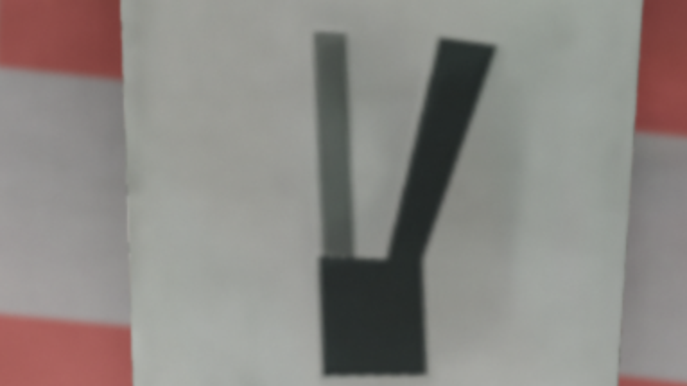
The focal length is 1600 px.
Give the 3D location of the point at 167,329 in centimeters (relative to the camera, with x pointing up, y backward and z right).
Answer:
(-1.7, -19.7, -2.2)

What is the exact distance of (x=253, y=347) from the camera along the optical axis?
197 millimetres

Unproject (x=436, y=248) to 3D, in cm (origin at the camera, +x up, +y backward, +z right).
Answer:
(-0.7, -19.3, 1.1)

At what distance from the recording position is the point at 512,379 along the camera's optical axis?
0.648ft

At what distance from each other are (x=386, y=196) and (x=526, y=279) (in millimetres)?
20

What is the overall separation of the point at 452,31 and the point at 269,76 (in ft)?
0.072

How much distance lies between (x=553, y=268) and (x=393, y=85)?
1.17 inches

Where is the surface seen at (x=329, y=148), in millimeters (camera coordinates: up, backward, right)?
(5, -191, -2)

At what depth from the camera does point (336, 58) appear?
0.188 metres

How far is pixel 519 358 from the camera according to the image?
0.197m

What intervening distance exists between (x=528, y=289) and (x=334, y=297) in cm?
2.4

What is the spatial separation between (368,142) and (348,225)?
1.0 centimetres

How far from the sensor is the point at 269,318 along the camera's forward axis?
196 mm

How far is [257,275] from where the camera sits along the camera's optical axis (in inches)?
7.68

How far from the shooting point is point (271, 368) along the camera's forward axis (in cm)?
19.8

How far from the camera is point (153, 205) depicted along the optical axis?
193mm

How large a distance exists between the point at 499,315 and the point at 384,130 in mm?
27

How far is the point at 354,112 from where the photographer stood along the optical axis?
0.621 ft
